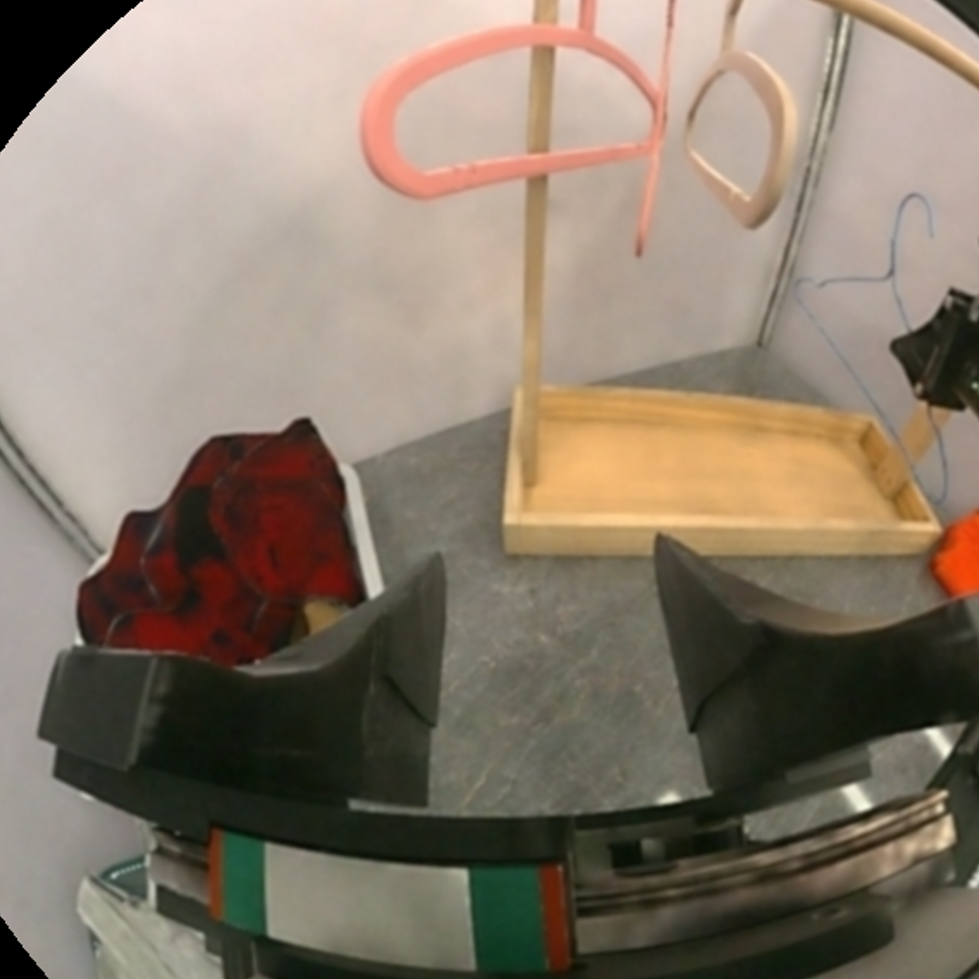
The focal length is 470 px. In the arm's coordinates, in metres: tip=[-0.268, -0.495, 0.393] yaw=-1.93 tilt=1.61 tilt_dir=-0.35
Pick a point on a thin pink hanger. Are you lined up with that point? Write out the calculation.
Thin pink hanger: at (659, 121)
Where the gripper would land, going straight down: (540, 742)
Error right in the image ≈ 0.068 m
Error up in the image ≈ 0.201 m
Image right, in the arm's axes = (cos(yaw), sin(yaw)) = (cos(-1.93), sin(-1.93)) = (-0.352, -0.936)
Image up, in the arm's axes = (-sin(yaw), cos(yaw)) = (0.936, -0.352)
Move = error right · image right + error up · image up = 0.068 · (-0.352, -0.936) + 0.201 · (0.936, -0.352) = (0.164, -0.134) m
New position = tip + move = (-0.268, -0.495) + (0.164, -0.134) = (-0.104, -0.629) m
Distance to move = √(0.164² + (-0.134)²) = 0.212 m
Lined up (within 0.02 m)? 0.212 ≥ 0.02, so no
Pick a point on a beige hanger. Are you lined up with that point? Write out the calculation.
Beige hanger: at (778, 111)
Where the gripper would land, going straight down: (540, 742)
Error right in the image ≈ 0.094 m
Error up in the image ≈ 0.114 m
Image right, in the arm's axes = (cos(yaw), sin(yaw)) = (cos(-1.93), sin(-1.93)) = (-0.352, -0.936)
Image up, in the arm's axes = (-sin(yaw), cos(yaw)) = (0.936, -0.352)
Move = error right · image right + error up · image up = 0.094 · (-0.352, -0.936) + 0.114 · (0.936, -0.352) = (0.074, -0.128) m
New position = tip + move = (-0.268, -0.495) + (0.074, -0.128) = (-0.194, -0.623) m
Distance to move = √(0.074² + (-0.128)²) = 0.148 m
Lined up (within 0.02 m)? 0.148 ≥ 0.02, so no
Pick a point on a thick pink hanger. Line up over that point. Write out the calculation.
Thick pink hanger: at (440, 57)
Where the gripper would land, going straight down: (540, 742)
Error right in the image ≈ -0.045 m
Error up in the image ≈ 0.169 m
Image right, in the arm's axes = (cos(yaw), sin(yaw)) = (cos(-1.93), sin(-1.93)) = (-0.352, -0.936)
Image up, in the arm's axes = (-sin(yaw), cos(yaw)) = (0.936, -0.352)
Move = error right · image right + error up · image up = -0.045 · (-0.352, -0.936) + 0.169 · (0.936, -0.352) = (0.174, -0.017) m
New position = tip + move = (-0.268, -0.495) + (0.174, -0.017) = (-0.094, -0.512) m
Distance to move = √(0.174² + (-0.017)²) = 0.175 m
Lined up before the move (within 0.02 m)? 0.175 ≥ 0.02, so no
